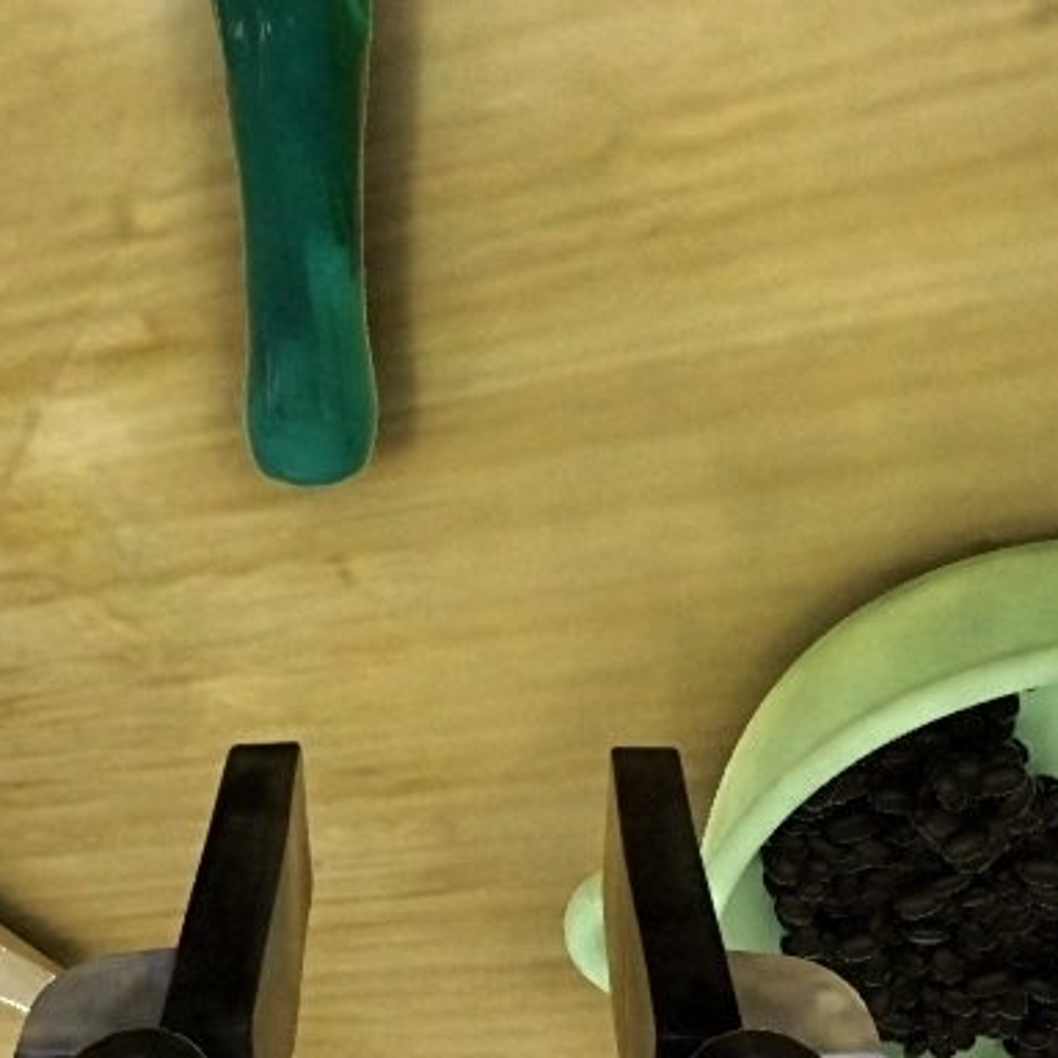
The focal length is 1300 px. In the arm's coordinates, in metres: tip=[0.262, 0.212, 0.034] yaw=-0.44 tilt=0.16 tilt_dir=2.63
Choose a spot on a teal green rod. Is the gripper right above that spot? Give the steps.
Teal green rod: at (296, 114)
Going straight down, the gripper lands at: (564, 380)
Offset right in the image ≈ -0.042 m
Offset up in the image ≈ 0.052 m
Image right, in the arm's axes = (cos(yaw), sin(yaw)) = (cos(-0.44), sin(-0.44)) = (0.905, -0.426)
Image up, in the arm's axes = (-sin(yaw), cos(yaw)) = (0.426, 0.905)
Move = offset right × image right + offset up × image up = -0.042 × (0.905, -0.426) + 0.052 × (0.426, 0.905) = (-0.016, 0.065) m
Target = tip + move = (0.262, 0.212) + (-0.016, 0.065) = (0.246, 0.277) m
Distance to move = √((-0.016)² + 0.065²) = 0.067 m
Lined up (within 0.02 m)? 0.067 ≥ 0.02, so no
